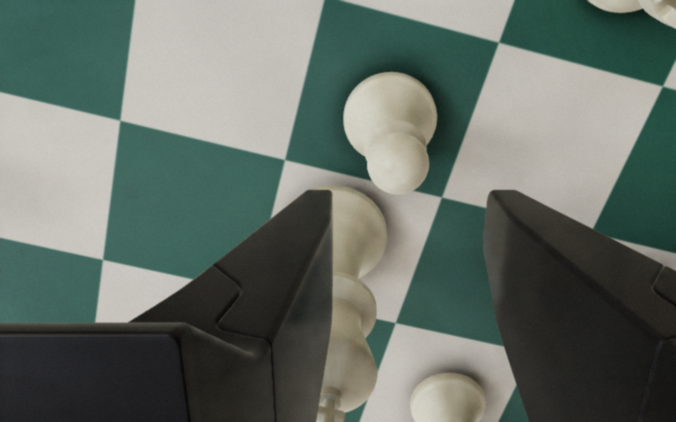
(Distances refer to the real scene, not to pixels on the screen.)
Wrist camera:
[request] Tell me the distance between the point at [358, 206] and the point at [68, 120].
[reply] About 2.7 inches, straight-line.
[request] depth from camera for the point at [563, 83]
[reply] That's 6.1 inches.
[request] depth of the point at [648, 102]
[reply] Looks like 6.2 inches.
